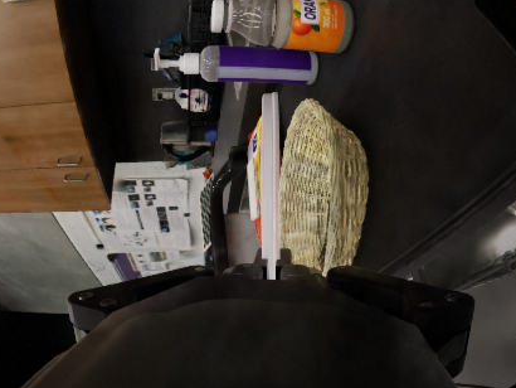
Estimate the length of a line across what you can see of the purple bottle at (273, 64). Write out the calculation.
Real size ≈ 15.3 cm
Endpoints: (198, 63), (318, 66)
Size in pixels = √((318 − 198)² + (66 − 63)²) = 120 px
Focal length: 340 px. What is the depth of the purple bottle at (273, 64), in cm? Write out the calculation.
Depth = focal length × real size / size in pixels = 340 × 15.3 / 120 = 43.4 cm
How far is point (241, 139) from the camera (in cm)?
83.4
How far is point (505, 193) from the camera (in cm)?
17.1
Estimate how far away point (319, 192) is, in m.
0.420
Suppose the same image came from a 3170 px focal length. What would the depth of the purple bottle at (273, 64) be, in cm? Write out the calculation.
Depth = focal length × real size / size in pixels = 3170 × 15.3 / 120 = 404.2 cm
